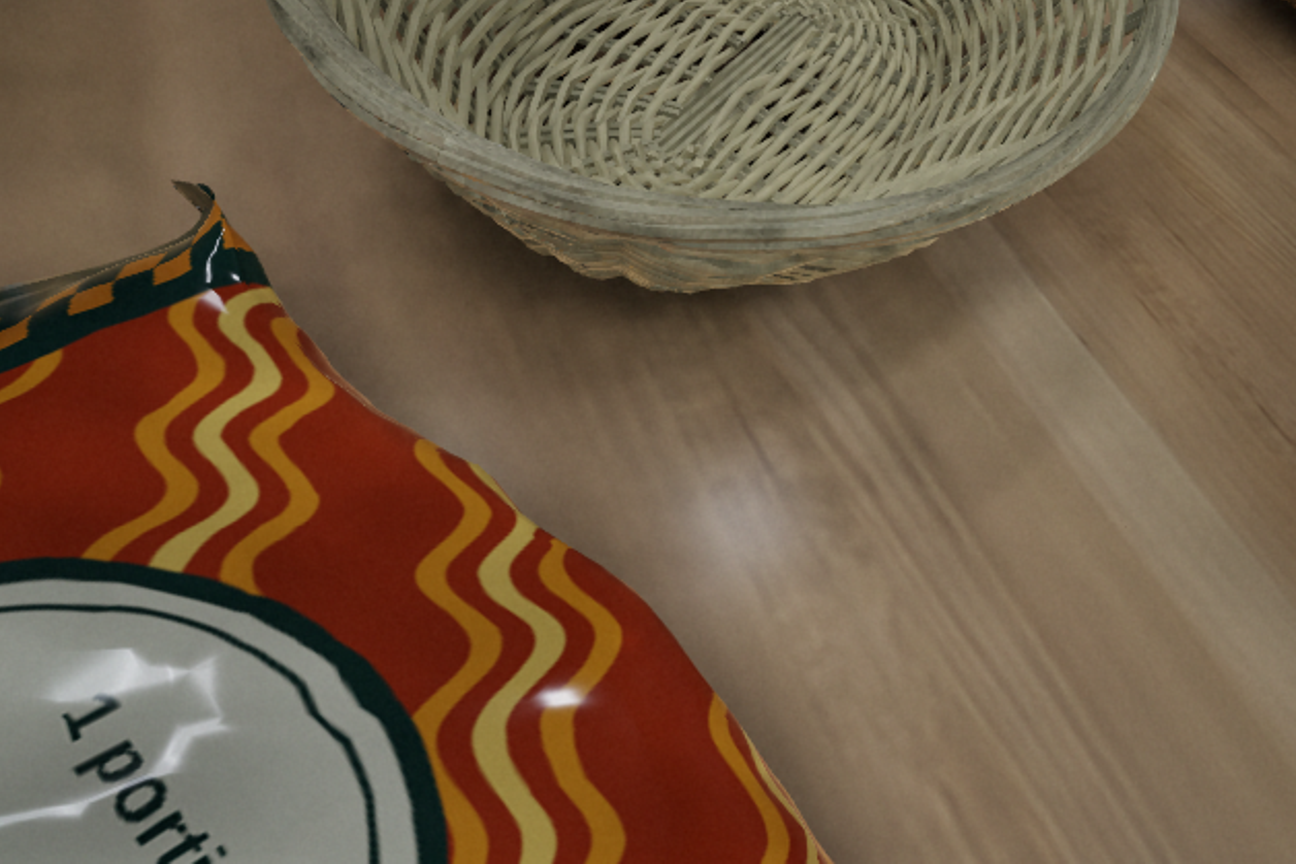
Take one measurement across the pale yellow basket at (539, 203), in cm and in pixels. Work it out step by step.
Real size ≈ 11.7 cm
Edges: (376, 133), (1118, 133)
Size in the image = 1118 − 376 = 742 px
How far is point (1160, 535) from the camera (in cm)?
16.3
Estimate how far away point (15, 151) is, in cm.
15.5
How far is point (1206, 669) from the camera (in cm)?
14.7
